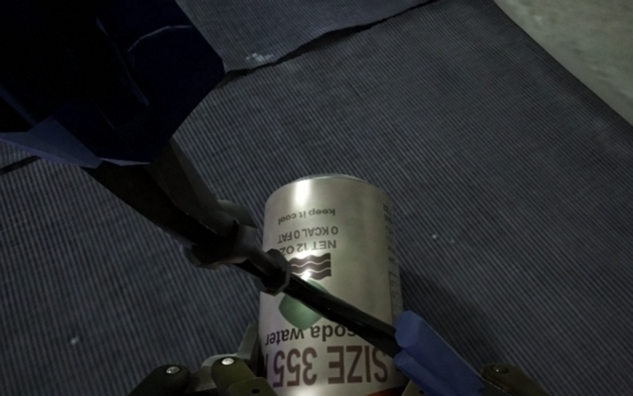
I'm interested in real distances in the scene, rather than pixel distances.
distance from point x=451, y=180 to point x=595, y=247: 3.7 inches
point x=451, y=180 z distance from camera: 11.2 inches
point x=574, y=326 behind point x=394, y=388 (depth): 3.2 inches
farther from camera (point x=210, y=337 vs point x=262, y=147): Point x=262, y=147
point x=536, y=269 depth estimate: 10.0 inches
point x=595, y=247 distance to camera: 10.2 inches
